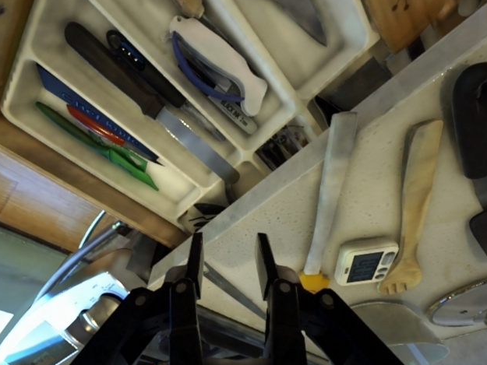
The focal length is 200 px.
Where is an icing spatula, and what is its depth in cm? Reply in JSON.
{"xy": [79, 44], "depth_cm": 23.5}
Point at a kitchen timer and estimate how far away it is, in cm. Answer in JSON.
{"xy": [361, 267], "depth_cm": 25.5}
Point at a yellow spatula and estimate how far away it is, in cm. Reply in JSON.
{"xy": [314, 282], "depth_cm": 27.9}
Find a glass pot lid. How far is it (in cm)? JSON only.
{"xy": [478, 299], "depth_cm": 31.5}
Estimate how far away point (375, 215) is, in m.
0.226
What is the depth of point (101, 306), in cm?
28.2
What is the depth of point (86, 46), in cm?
23.5
